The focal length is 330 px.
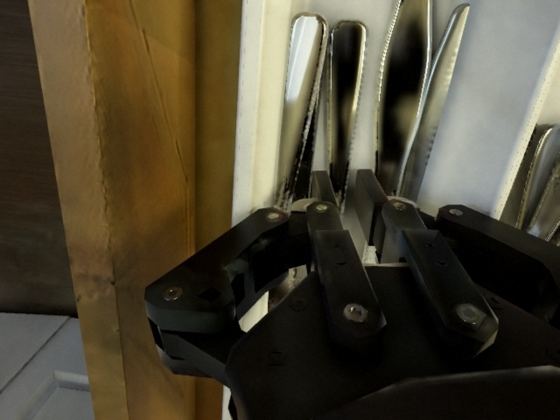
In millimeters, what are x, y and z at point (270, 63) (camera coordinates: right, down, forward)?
(-3, -52, 119)

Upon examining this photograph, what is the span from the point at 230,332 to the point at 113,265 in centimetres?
4.4

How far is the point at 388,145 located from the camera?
0.161 metres

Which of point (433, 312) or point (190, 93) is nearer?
point (433, 312)

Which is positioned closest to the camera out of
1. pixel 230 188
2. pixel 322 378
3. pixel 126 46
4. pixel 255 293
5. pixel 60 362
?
pixel 322 378

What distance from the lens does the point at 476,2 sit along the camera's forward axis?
13.7 cm

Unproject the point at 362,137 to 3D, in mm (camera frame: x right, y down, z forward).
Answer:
(41, -36, 165)

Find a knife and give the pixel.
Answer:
[344,120]

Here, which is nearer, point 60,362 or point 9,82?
point 9,82

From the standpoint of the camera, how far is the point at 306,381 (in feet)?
0.222

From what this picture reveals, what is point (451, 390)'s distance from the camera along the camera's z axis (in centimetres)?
4.0

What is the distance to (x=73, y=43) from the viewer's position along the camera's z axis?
0.079 m

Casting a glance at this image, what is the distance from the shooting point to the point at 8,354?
3.187ft

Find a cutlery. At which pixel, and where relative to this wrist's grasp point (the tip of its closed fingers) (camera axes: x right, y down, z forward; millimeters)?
(418,147), offset (36, -18, -9)

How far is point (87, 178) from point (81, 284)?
0.036 m

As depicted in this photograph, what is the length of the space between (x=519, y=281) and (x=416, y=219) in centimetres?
4.0

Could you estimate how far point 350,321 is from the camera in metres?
0.073

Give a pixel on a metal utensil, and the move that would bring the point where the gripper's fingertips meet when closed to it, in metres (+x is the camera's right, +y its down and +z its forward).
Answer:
(527, 208), offset (0.092, 0.011, -0.005)

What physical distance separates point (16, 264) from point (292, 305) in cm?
135.4

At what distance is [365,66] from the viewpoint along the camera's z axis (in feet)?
0.495
